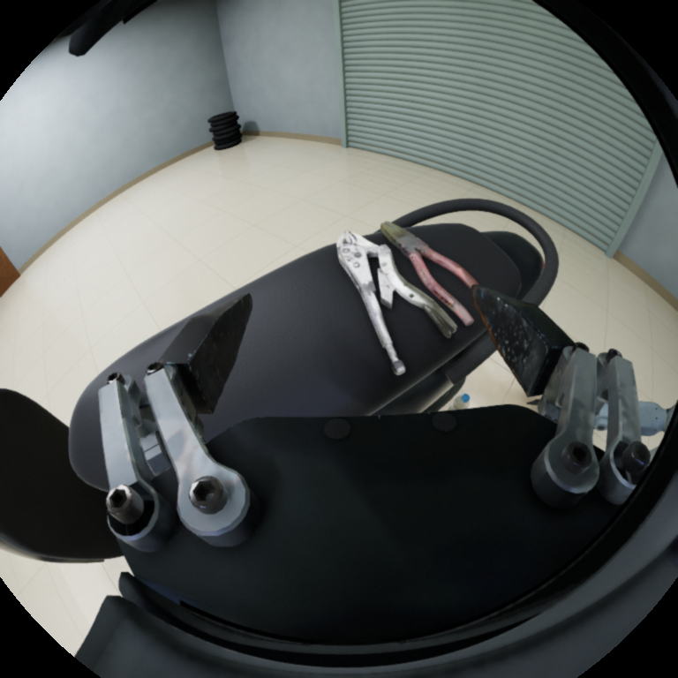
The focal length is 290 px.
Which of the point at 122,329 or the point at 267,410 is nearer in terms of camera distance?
the point at 267,410

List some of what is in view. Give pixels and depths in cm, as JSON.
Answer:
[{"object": "silver locking pliers", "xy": [357, 253], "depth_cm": 35.3}, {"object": "red-handled pliers", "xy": [406, 238], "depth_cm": 37.1}]

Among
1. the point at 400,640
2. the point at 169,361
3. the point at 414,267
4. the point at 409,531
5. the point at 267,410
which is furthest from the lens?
the point at 414,267

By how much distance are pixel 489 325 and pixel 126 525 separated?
12.6cm

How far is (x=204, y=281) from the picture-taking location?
165.8 centimetres

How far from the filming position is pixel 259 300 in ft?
1.254

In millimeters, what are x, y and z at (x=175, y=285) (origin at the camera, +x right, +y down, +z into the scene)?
(-1089, -355, 1662)

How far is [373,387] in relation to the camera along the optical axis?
295 mm

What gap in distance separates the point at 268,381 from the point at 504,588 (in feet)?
1.008

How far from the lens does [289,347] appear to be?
328 millimetres

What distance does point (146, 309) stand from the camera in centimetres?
155.4

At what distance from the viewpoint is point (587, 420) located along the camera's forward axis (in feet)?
0.114

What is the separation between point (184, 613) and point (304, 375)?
0.989 feet

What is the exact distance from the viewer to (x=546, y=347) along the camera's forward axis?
0.068 meters

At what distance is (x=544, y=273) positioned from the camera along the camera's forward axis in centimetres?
32.7

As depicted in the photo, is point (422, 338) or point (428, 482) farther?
point (422, 338)

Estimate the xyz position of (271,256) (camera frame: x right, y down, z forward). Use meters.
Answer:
(-0.434, -0.531, 1.748)

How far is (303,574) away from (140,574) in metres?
0.024
